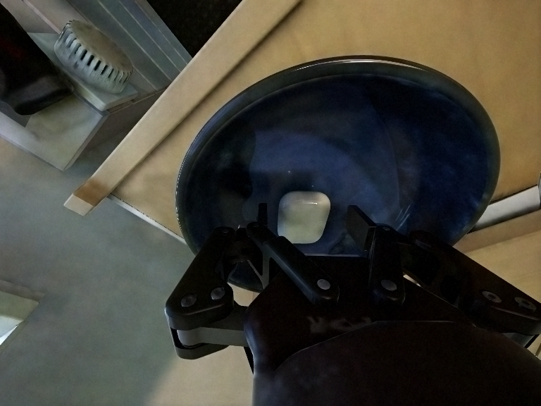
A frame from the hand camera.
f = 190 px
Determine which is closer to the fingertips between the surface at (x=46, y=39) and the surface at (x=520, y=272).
surface at (x=520, y=272)
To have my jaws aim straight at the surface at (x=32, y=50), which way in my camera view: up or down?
up
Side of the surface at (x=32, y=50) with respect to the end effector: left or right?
left
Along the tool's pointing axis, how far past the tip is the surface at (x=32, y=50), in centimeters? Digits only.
5.7
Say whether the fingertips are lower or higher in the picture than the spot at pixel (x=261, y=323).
higher
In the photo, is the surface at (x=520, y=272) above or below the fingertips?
below
